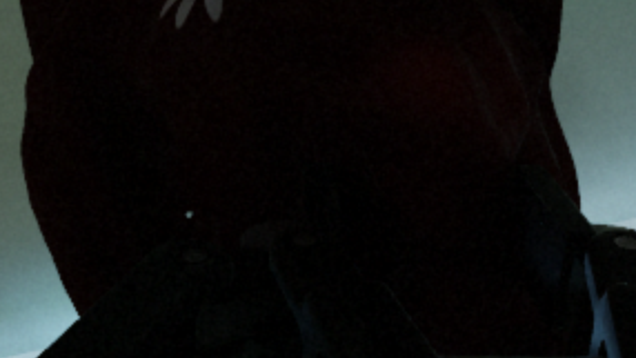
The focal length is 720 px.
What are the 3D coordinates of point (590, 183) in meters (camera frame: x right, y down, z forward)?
(0.214, 0.004, 0.575)

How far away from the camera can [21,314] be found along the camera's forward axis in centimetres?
64.0

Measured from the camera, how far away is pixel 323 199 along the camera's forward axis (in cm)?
14.5

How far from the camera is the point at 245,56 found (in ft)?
0.579

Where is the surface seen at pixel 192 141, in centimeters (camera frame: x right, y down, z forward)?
(-3.3, -1.0, 19.1)

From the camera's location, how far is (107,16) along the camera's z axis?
21.7 centimetres

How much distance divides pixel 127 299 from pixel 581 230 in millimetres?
83

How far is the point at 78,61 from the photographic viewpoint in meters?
0.225

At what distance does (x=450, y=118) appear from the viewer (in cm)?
15.3

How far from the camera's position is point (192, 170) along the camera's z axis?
19.3 cm

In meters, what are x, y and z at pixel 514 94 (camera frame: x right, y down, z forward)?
(0.048, -0.021, 0.178)

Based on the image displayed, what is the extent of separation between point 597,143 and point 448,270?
1.476 ft

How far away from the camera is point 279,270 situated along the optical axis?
0.118m

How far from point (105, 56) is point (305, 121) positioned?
8.1cm

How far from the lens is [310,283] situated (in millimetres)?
111
